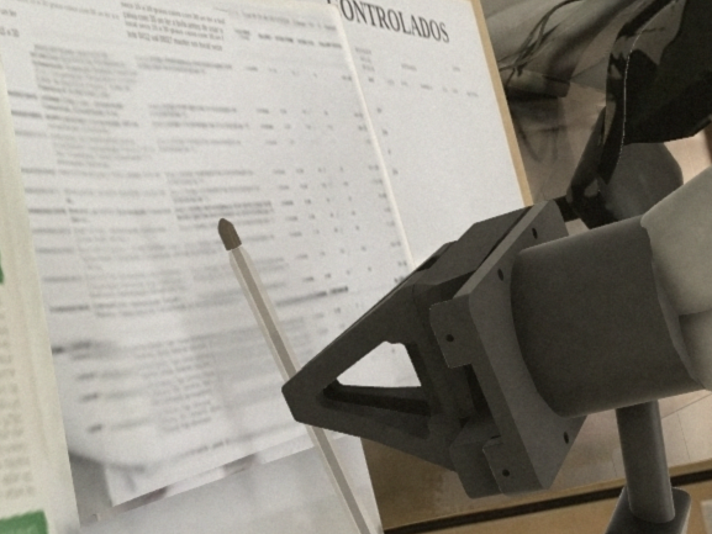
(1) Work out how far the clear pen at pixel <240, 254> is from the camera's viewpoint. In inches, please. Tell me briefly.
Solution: Approximately 17.4 inches.
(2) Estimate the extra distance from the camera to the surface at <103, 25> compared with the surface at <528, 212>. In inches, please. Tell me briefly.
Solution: Something like 3.2 inches.
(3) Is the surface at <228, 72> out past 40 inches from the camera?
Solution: no
